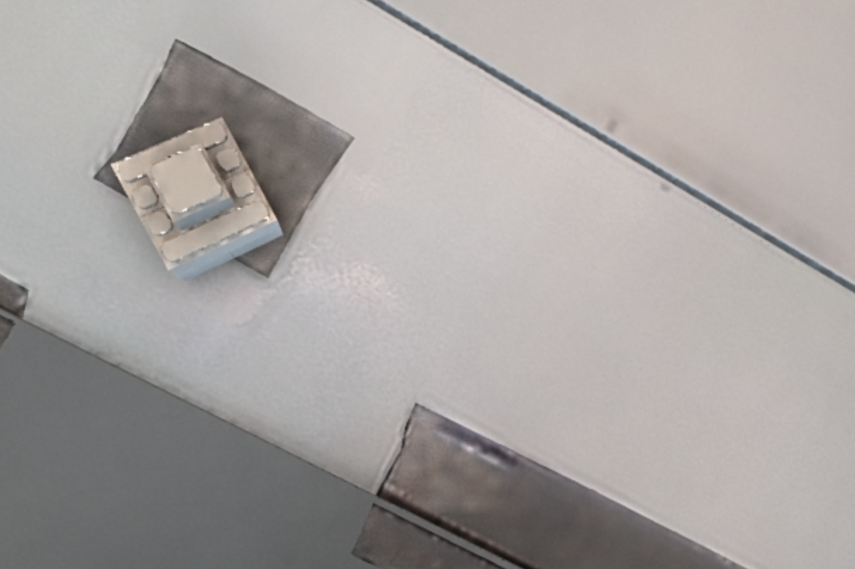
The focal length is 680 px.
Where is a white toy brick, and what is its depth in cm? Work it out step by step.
Position in the image: (186, 179)
Edges: (166, 140), (230, 259)
Span in pixels = sqrt((230 - 166)**2 + (259 - 140)**2) = 135 px
Physical span ~ 3.6 cm
Distance = focal length * physical span / span in pixels = 680 * 3.6 / 135 = 18.1 cm
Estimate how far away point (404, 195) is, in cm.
21.4
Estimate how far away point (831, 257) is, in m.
0.24
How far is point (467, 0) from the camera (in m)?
0.22
